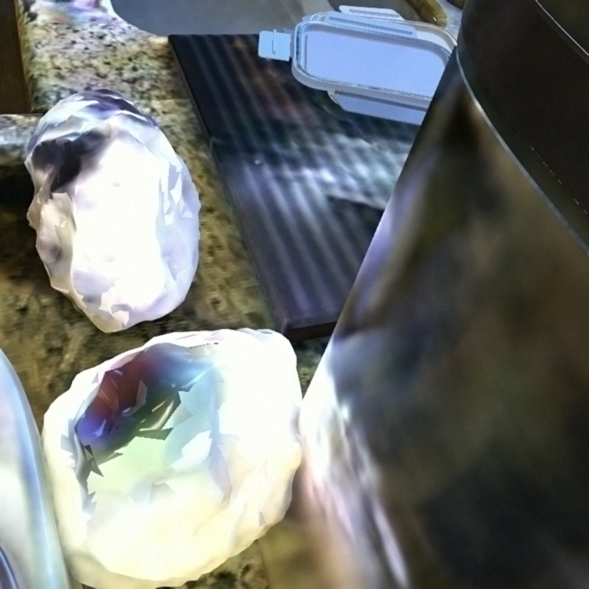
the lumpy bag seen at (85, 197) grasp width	97 mm
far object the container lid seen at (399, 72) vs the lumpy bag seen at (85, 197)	The container lid
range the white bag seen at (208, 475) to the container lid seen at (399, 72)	534 mm
